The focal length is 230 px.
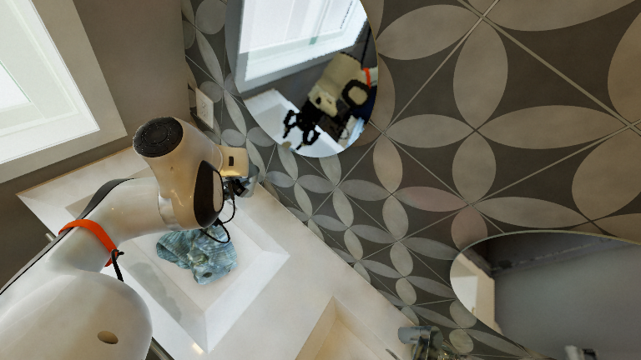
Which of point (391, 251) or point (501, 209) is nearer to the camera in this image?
point (501, 209)

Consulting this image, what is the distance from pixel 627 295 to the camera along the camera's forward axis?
1.230 ft

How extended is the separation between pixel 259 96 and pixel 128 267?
582mm

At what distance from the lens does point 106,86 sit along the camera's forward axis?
57.7cm

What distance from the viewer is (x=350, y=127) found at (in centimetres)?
49.2

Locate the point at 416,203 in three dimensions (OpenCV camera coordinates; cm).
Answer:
(22.0, 5.5, 52.1)

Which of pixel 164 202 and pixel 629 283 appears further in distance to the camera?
pixel 629 283

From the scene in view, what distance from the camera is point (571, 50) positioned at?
27.3cm

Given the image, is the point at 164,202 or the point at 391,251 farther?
the point at 391,251

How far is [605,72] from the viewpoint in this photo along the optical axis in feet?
0.878

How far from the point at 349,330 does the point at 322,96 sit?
0.825 meters

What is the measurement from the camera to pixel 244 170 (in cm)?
47.7

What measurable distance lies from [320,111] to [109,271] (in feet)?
2.204

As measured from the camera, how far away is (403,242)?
61.5cm

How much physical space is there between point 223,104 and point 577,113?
792 millimetres

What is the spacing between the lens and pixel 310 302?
72.3 cm

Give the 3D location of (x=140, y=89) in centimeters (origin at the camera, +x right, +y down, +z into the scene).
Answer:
(-52.3, -26.3, 65.9)
